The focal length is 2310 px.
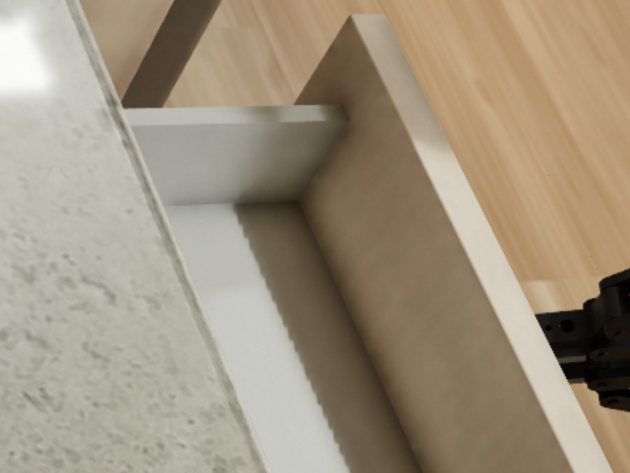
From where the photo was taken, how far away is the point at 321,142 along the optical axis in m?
1.016

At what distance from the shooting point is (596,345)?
3.176ft

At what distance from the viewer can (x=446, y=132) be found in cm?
226.8

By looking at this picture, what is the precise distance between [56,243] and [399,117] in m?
0.227

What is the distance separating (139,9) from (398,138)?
122 millimetres

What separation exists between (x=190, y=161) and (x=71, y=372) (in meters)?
0.240

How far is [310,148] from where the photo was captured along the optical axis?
1.016 meters

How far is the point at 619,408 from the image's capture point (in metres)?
1.018

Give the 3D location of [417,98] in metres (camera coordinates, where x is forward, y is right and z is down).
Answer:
(0.991, 0.044, -0.059)

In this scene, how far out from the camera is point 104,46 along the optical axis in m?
0.973

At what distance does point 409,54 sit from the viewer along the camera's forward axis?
231.8 cm

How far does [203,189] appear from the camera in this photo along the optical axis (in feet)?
3.318

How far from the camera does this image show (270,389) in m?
0.970

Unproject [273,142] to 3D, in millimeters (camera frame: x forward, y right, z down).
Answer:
(1001, -18, -40)

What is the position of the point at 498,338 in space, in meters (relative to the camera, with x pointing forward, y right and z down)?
(0.929, 0.074, 0.041)
